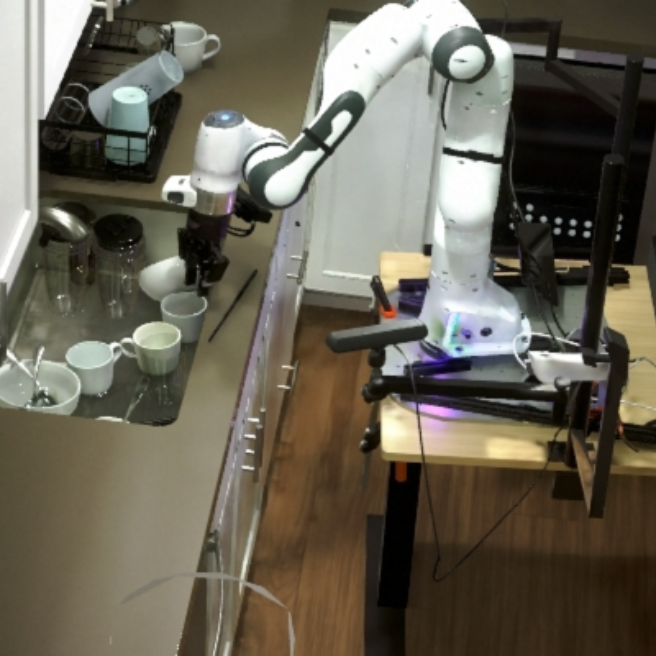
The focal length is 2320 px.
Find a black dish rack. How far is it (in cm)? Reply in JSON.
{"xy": [171, 104], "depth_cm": 486.1}
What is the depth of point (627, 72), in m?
4.563
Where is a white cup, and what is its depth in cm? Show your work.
Pixel: (95, 374)
Edges: (93, 341), (93, 396)
Apparent span = 396 - 341 = 55 px
Actual span: about 10.7 cm
Distance from the camera = focal length * actual span / apparent span = 2320 * 10.7 / 55 = 451.3 cm
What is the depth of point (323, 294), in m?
5.808
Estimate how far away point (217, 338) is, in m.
4.195
